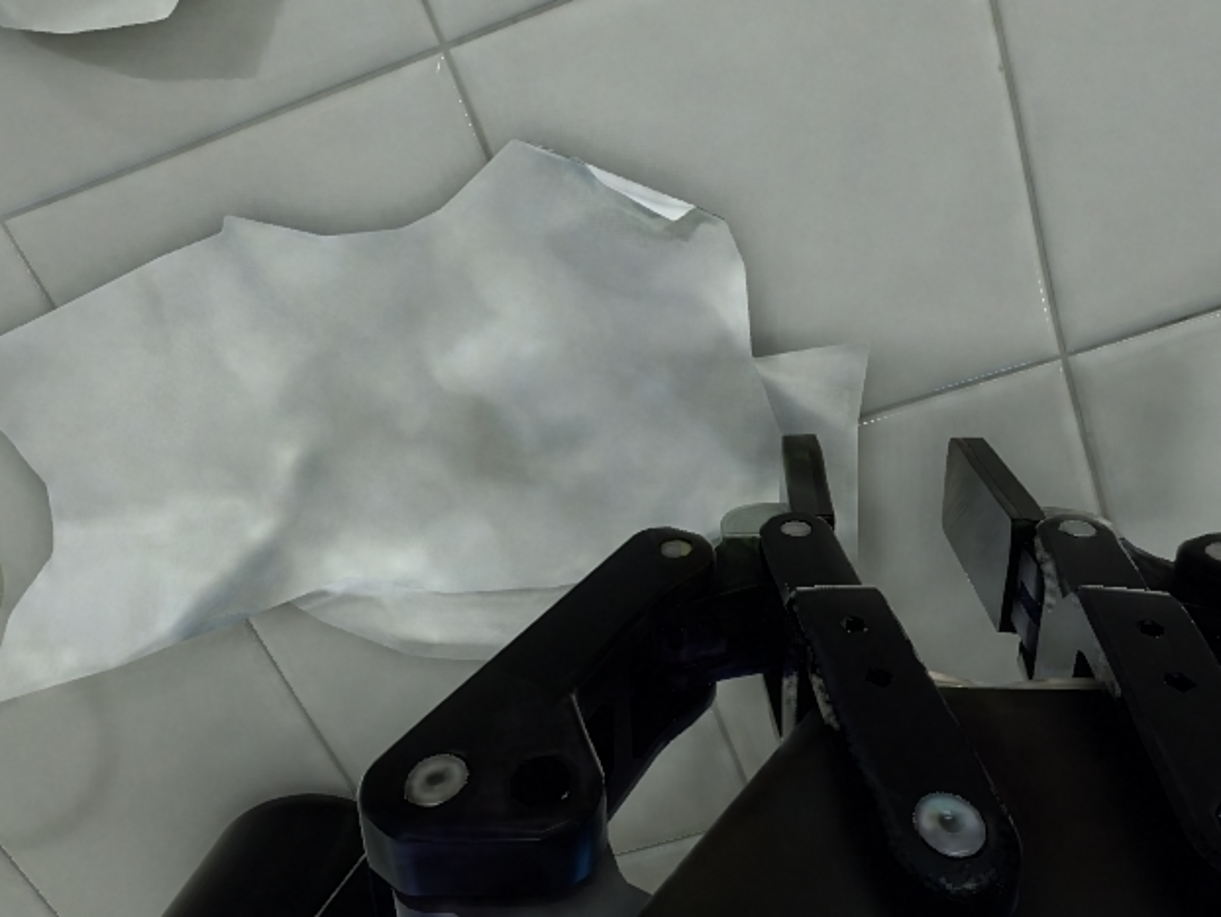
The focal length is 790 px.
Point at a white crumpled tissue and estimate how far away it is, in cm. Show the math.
Position in the image: (529, 309)
Edge pixels: (17, 451), (867, 360)
Size in pixels = sqrt((867 - 17)**2 + (451 - 360)**2) = 855 px
Real size ~ 20.4 cm
Distance from the camera = focal length * real size / size in pixels = 790 * 20.4 / 855 = 18.8 cm
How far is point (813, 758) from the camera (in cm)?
8.2
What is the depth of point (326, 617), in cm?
21.0
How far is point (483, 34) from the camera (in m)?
0.168
